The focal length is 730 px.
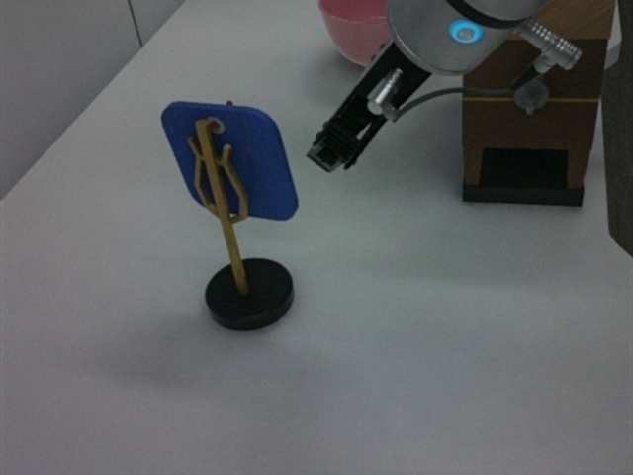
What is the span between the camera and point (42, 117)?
0.805 meters

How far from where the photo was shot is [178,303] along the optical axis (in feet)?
1.930

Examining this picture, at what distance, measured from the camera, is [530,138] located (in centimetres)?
58.4

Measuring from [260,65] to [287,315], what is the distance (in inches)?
16.89

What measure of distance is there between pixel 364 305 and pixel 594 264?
18.2 cm

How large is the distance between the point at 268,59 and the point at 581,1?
470 mm

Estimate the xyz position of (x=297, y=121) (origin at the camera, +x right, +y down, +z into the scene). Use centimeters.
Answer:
(-2.1, -12.5, 78.3)

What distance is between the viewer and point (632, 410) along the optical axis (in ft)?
1.523

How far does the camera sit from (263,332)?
0.553 metres

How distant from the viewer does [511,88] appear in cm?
37.1

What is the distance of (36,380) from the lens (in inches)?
21.36

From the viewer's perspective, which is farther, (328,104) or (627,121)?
(627,121)

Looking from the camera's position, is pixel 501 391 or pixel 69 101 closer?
pixel 501 391

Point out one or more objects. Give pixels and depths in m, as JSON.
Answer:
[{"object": "music stand", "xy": [264, 298], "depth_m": 0.557}]

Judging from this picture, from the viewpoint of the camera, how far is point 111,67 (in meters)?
0.930

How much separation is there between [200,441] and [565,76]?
0.371m

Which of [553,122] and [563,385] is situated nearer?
[563,385]

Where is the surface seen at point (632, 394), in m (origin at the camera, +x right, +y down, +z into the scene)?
(0.205, 0.102, 0.473)
